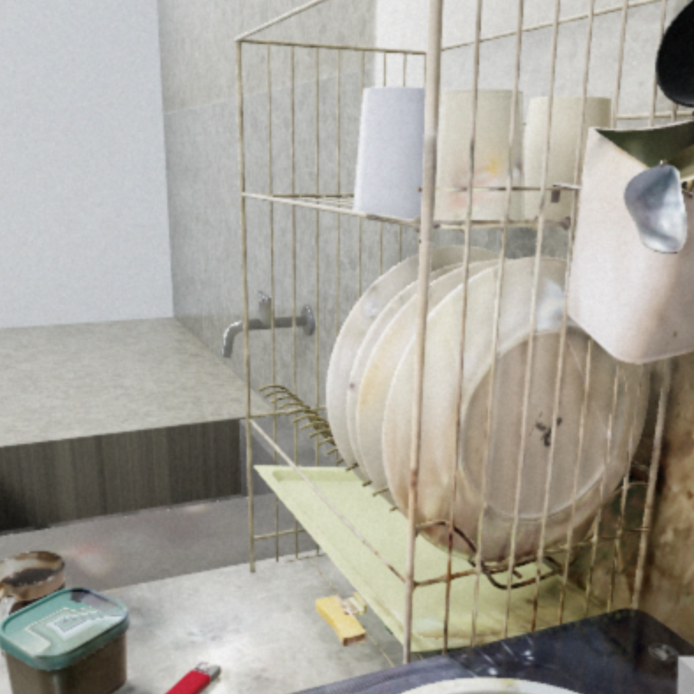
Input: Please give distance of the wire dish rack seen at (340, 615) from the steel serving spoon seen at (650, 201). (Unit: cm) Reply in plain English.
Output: My estimate is 39.0 cm.
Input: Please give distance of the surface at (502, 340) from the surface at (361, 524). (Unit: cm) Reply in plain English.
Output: My estimate is 35.3 cm.
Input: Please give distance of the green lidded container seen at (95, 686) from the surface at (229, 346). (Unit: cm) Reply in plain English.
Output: My estimate is 66.6 cm.
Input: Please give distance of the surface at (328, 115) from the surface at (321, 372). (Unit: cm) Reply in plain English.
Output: My estimate is 40.6 cm.
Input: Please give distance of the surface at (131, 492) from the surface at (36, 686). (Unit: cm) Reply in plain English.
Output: My estimate is 80.6 cm.
